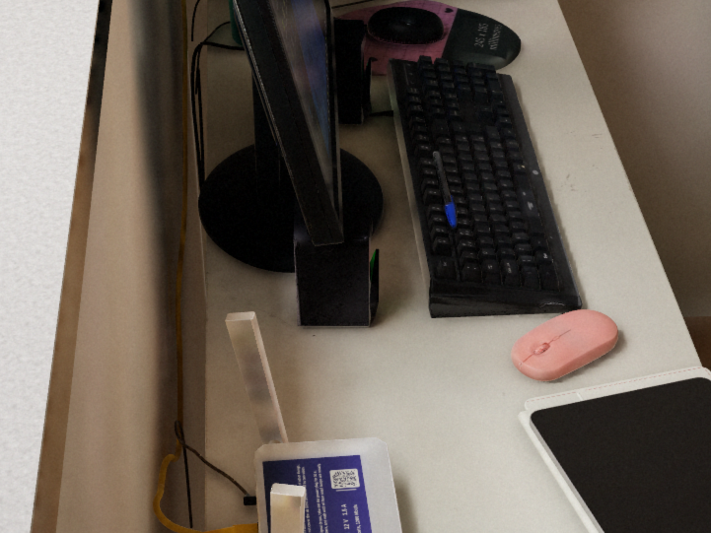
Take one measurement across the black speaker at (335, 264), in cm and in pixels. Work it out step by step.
Real span ≈ 8.2 cm
Edges: (294, 264), (378, 264)
Apparent span = 378 - 294 = 84 px
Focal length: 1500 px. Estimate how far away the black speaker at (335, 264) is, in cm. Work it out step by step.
Distance = focal length × real span / apparent span = 1500 × 8.2 / 84 = 146.4 cm
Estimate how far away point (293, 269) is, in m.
1.47
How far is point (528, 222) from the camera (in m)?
1.50
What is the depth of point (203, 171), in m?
2.07
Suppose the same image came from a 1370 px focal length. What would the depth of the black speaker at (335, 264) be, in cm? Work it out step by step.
Distance = focal length × real span / apparent span = 1370 × 8.2 / 84 = 133.7 cm
